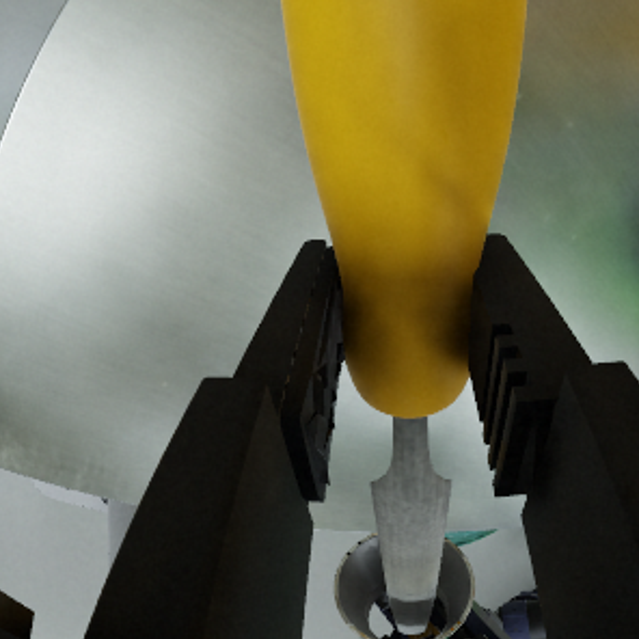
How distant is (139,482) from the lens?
0.322 m

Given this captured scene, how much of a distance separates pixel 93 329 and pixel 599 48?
0.399 m

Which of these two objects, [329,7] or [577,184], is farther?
[577,184]

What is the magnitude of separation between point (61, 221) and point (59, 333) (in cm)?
7.2

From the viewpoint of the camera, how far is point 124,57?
178 millimetres

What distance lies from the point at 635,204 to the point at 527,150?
0.158 metres

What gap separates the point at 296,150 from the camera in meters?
0.228

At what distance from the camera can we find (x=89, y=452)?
11.57 inches

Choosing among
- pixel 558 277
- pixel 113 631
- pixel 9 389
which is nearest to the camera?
pixel 113 631

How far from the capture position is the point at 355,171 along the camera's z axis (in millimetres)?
44

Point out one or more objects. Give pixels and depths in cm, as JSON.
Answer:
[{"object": "hollow metal cylinder", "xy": [368, 577], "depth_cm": 18.0}]

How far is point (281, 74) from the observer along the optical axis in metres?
0.204

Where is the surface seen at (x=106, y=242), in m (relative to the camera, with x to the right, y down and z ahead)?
(-0.121, -0.041, 0.225)

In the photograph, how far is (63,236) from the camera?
0.707 ft

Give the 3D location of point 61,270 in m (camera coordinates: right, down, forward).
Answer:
(-0.152, -0.026, 0.225)

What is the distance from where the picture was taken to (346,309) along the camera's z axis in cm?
6.3

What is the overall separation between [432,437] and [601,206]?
263 mm

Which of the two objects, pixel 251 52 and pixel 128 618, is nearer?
pixel 128 618
